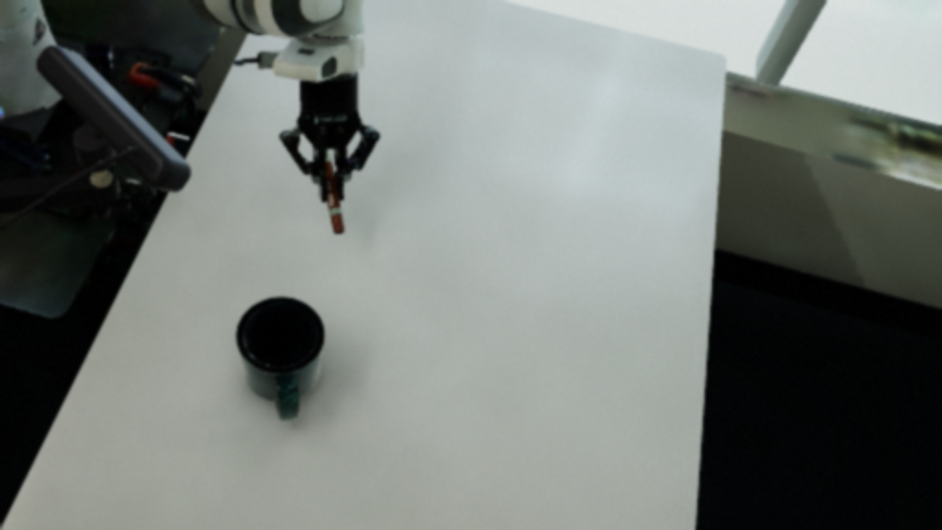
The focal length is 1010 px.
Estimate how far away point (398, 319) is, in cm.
137.0
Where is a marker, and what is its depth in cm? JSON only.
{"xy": [332, 192], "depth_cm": 136.7}
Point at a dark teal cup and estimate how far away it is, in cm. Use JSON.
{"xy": [289, 332], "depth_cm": 131.1}
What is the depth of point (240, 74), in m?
1.563
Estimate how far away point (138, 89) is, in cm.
148.1
